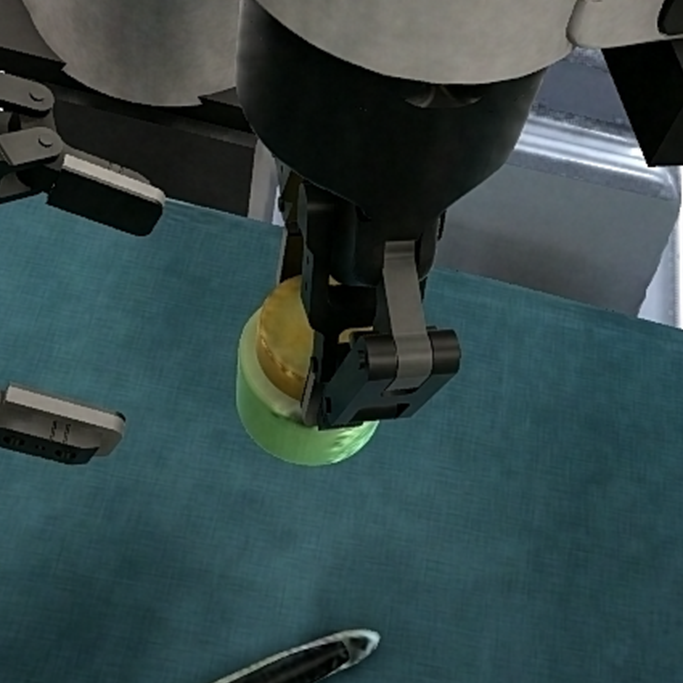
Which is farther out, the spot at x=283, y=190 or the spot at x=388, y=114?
the spot at x=283, y=190
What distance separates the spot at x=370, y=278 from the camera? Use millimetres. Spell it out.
two hundred eighty-three millimetres
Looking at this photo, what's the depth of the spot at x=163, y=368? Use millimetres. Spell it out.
five hundred twenty-four millimetres
